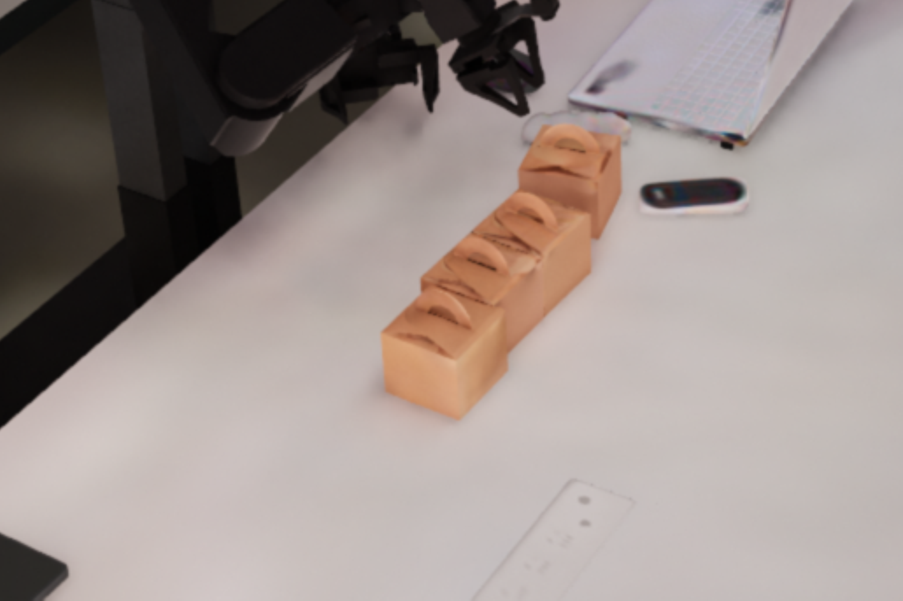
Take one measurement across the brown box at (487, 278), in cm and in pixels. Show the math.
True size ≈ 13.0 cm
Endpoints: (448, 251), (542, 318)
Apparent size = sqrt((542 - 448)^2 + (318 - 251)^2) = 115 px
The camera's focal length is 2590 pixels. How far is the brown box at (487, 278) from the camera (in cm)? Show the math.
Depth = focal length * true size / apparent size = 2590 * 13.0 / 115 = 292.8 cm
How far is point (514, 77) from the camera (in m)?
2.884
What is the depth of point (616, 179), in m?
3.009
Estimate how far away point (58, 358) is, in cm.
362.5
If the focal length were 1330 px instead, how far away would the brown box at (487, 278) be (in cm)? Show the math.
Depth = focal length * true size / apparent size = 1330 * 13.0 / 115 = 150.3 cm
